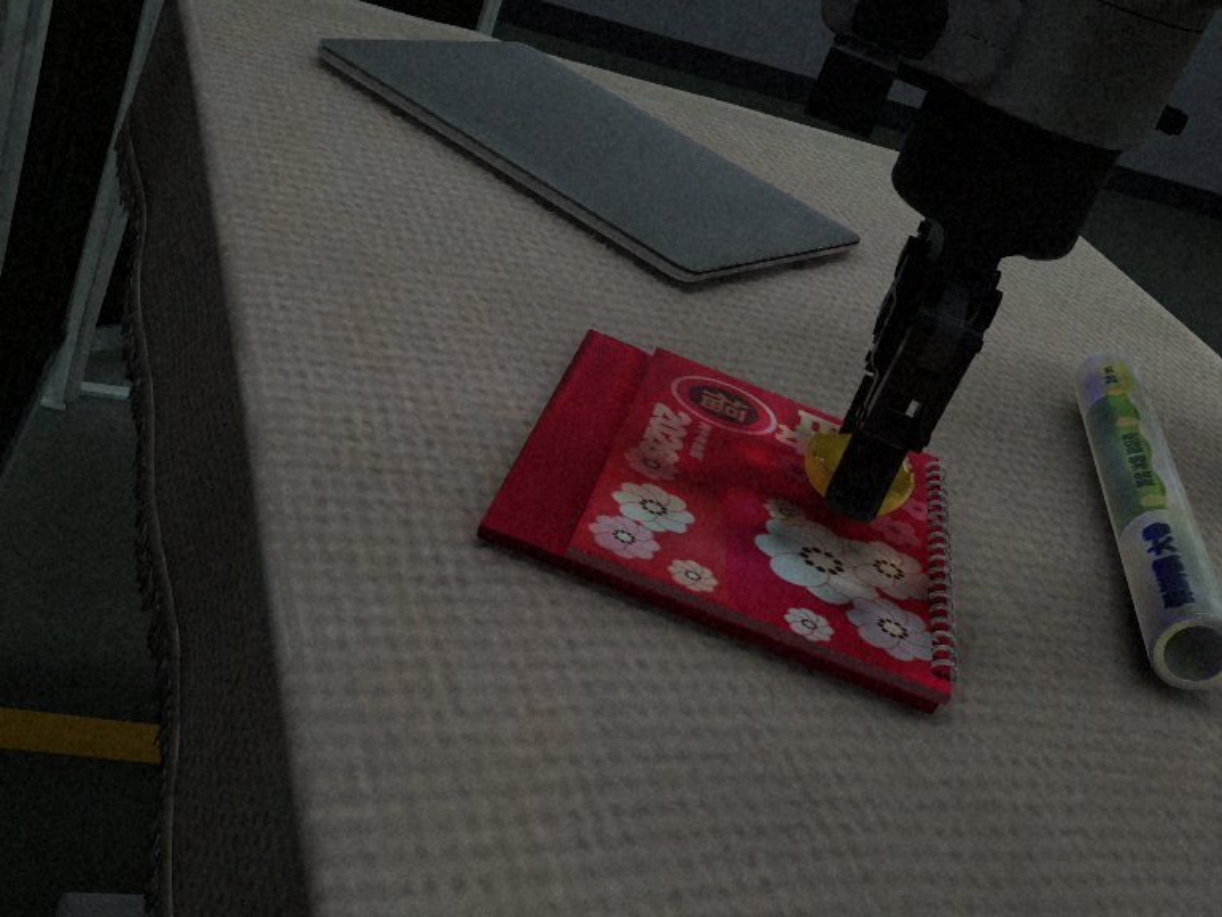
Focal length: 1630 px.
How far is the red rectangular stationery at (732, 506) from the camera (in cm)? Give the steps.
Physical size ≈ 18.6 cm
Endpoints: (533, 428), (954, 593)
Size in the image = √((954 - 533)² + (593 - 428)²) = 452 px
Depth = focal length · physical size / size in the image = 1630 · 18.6 / 452 = 67.1 cm
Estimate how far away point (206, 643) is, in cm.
60.1
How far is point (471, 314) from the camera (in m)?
0.772
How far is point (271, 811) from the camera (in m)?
0.472
